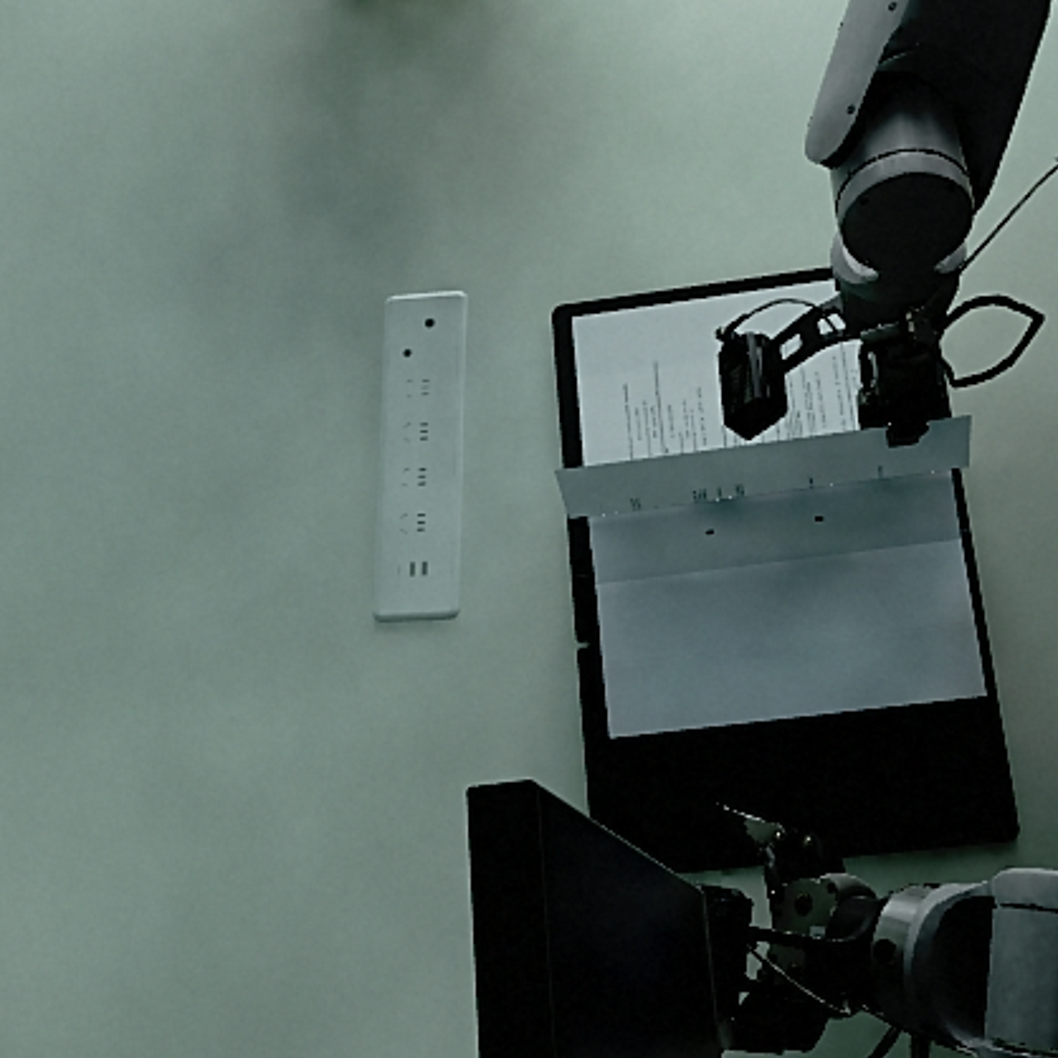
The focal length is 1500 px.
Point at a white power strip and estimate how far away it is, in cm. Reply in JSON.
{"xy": [436, 355], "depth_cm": 132.1}
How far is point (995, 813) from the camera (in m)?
1.13
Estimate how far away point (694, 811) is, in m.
1.17
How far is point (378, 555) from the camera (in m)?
1.27
